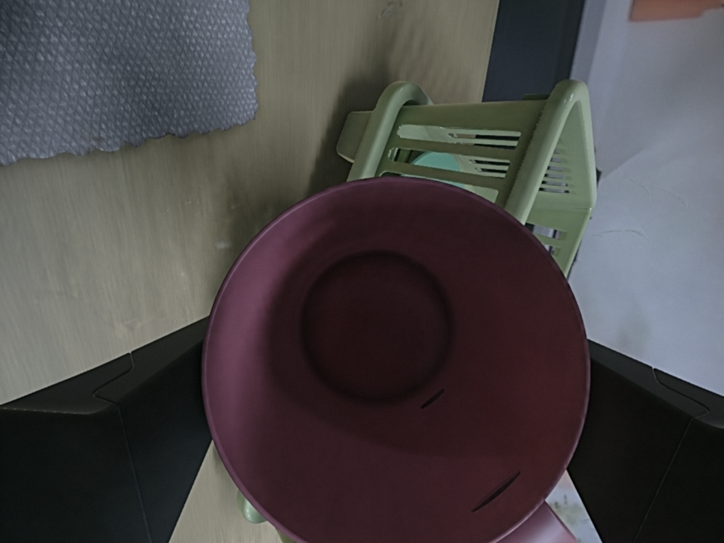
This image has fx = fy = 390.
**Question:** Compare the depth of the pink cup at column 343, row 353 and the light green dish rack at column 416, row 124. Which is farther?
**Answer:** The light green dish rack is deeper.

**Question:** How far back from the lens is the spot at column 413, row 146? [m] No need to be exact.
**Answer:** 0.30 m.

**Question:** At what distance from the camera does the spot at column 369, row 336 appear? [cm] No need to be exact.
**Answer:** It's roughly 16 cm from the lens.

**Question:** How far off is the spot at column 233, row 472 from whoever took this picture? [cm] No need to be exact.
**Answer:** I'd estimate 7 cm.

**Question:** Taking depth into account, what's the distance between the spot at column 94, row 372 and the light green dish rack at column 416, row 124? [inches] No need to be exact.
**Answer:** Approximately 11 in.

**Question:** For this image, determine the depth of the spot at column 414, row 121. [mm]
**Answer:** The spot at column 414, row 121 sits about 304 mm away.

